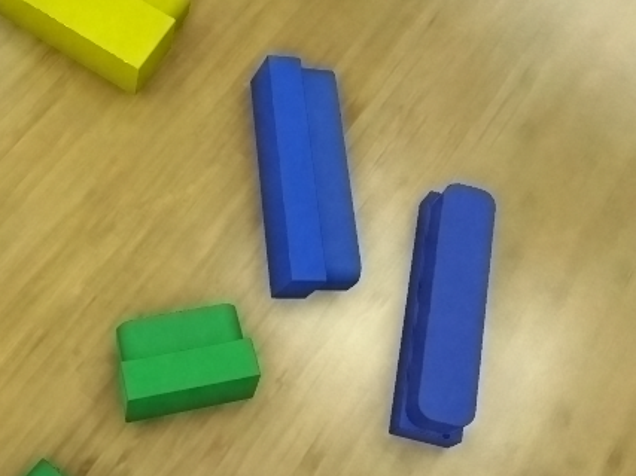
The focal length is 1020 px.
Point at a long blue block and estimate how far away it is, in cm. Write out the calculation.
Pixel: (453, 336)
Edges: (429, 442), (463, 184)
Size in pixels = √((463 − 429)² + (442 − 184)²) = 260 px
Actual size ≈ 13.0 cm
Depth = focal length × actual size / size in pixels = 1020 × 13.0 / 260 = 51.0 cm
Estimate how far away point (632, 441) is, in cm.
52.1
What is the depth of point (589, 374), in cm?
53.4
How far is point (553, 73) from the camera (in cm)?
61.4
